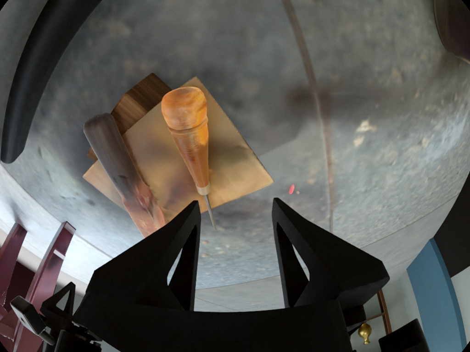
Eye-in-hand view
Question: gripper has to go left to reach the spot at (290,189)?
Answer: nope

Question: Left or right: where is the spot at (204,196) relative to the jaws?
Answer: left

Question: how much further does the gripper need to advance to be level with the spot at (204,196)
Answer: 4.1 inches

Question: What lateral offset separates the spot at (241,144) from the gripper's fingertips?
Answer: 0.3 inches right

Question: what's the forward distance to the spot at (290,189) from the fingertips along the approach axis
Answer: 8.3 inches

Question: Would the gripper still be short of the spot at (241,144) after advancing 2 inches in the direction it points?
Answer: yep

